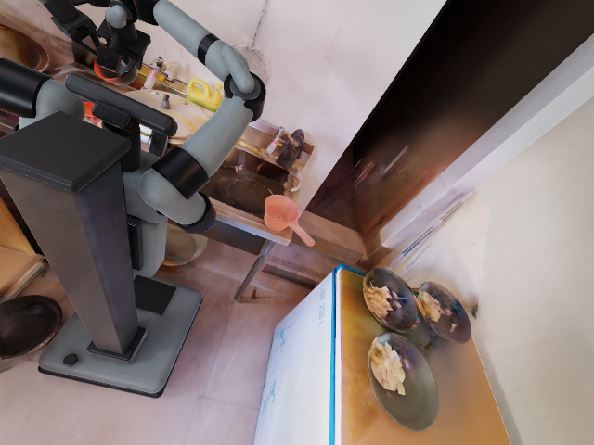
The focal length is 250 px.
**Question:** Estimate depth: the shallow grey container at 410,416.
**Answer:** 27.6 inches

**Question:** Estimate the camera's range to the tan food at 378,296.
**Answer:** 35.4 inches

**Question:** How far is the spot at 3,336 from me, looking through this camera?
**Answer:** 41.5 inches

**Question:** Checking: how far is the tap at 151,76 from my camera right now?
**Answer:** 40.8 inches

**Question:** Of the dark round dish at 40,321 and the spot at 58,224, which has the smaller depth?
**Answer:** the spot at 58,224

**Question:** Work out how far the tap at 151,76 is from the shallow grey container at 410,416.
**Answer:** 60.4 inches

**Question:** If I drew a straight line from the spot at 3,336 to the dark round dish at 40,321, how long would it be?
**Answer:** 4.5 inches

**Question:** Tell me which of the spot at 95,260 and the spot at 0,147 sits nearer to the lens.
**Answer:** the spot at 0,147

